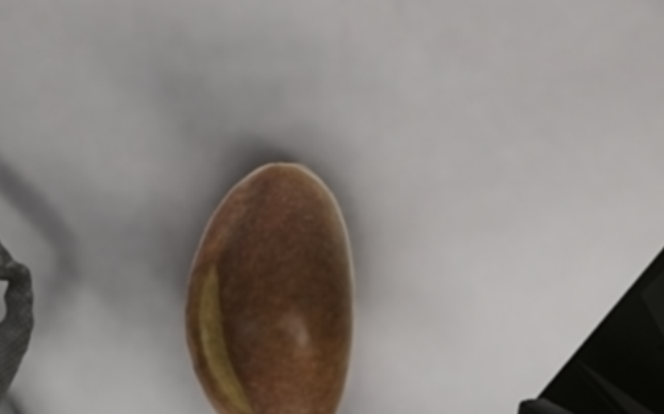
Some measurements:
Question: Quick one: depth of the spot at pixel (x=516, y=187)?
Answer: approx. 25 centimeters

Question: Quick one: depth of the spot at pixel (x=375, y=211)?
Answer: approx. 26 centimeters

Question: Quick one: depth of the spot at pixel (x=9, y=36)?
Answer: approx. 28 centimeters

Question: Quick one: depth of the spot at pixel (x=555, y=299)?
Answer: approx. 25 centimeters

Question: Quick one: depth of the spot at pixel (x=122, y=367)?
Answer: approx. 27 centimeters

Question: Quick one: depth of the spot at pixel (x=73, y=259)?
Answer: approx. 27 centimeters

